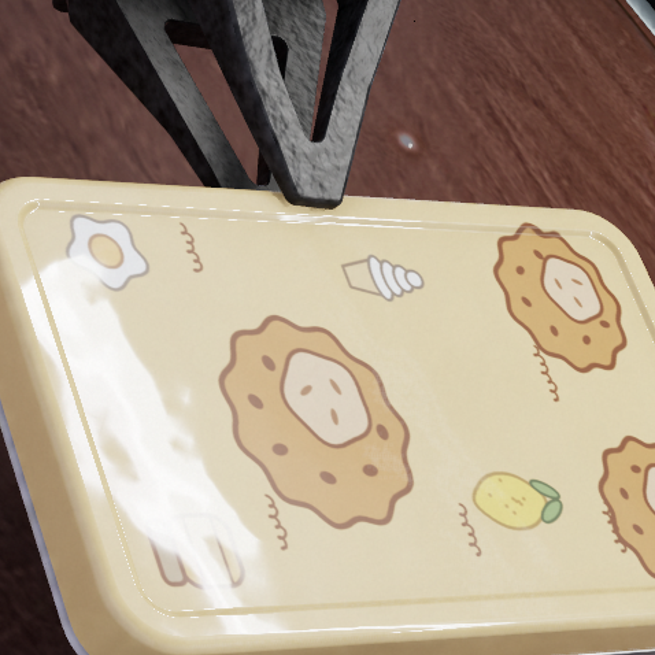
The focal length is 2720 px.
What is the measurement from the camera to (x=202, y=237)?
613 mm

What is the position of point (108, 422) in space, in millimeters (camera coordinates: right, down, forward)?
(-45, 20, 566)

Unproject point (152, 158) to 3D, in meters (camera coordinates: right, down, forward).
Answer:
(-0.049, -0.048, 0.765)

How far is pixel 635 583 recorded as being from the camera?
62.4 cm

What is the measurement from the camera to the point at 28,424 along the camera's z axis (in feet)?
1.849

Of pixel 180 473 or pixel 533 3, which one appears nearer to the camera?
pixel 180 473

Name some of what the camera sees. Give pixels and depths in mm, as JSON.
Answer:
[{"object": "pale yellow lid", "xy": [363, 459], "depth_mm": 600}]

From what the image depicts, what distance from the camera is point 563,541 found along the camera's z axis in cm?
61.9

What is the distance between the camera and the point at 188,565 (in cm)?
55.6

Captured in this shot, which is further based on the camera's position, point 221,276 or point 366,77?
point 366,77

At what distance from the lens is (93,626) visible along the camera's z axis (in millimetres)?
543

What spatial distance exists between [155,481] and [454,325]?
0.351 feet

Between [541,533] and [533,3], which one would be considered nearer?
[541,533]

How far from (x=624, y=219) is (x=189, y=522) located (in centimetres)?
32.9

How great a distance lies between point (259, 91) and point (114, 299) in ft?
0.238

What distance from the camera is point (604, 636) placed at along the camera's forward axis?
2.021 ft

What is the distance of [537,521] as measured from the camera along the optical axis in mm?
618

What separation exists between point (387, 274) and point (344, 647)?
107 millimetres
